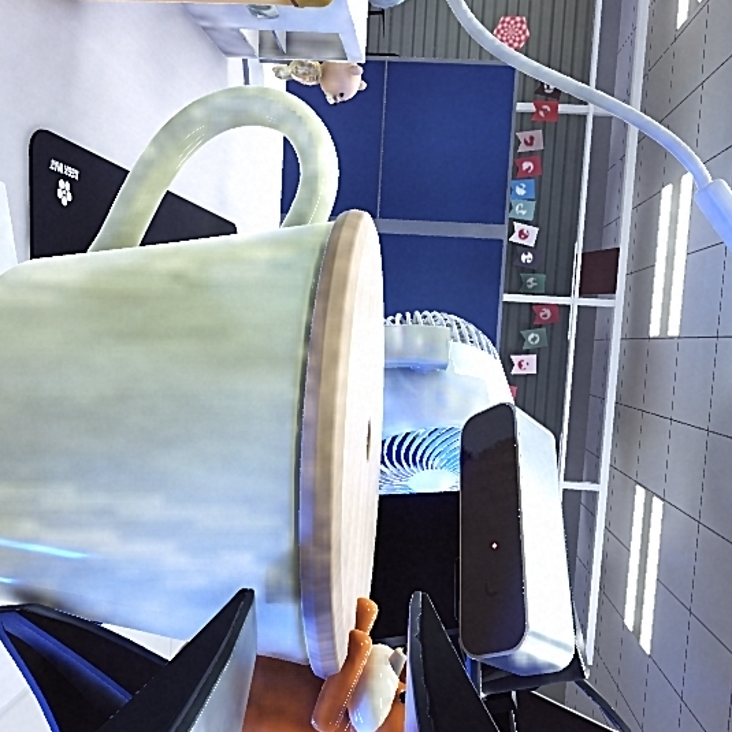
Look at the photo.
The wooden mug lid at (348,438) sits 0.11 metres from the camera.
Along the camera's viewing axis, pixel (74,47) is 0.33 metres out.
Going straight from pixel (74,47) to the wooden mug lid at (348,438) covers 0.32 metres.
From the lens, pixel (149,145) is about 0.16 metres away.
